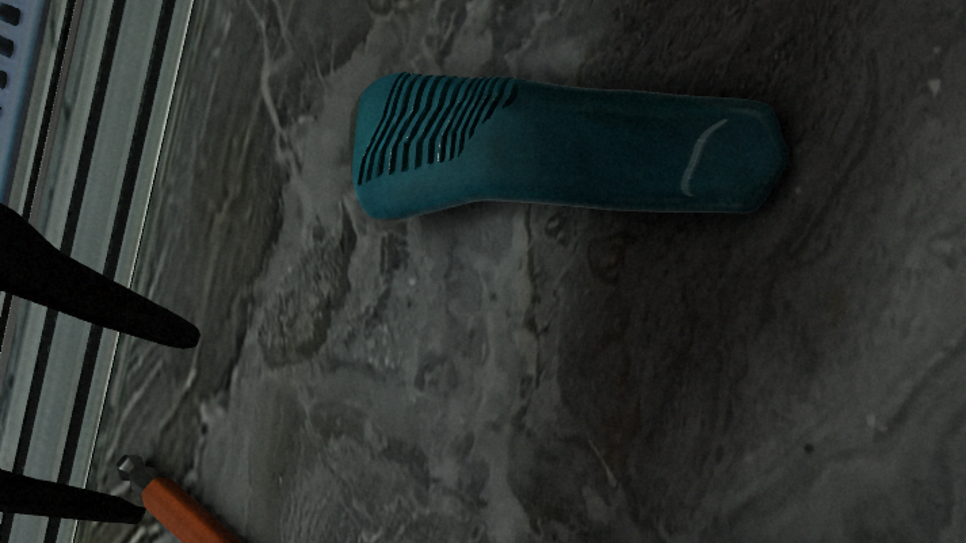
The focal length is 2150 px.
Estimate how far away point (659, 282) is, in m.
0.507
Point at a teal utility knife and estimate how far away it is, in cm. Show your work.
Location: (614, 134)
Edges: (566, 85), (569, 205)
Size in pixels = √((569 - 566)² + (205 - 85)²) = 120 px
Physical size ≈ 2.9 cm
Depth = focal length × physical size / size in pixels = 2150 × 2.9 / 120 = 52.0 cm
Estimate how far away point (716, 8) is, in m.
0.498
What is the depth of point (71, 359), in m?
0.702
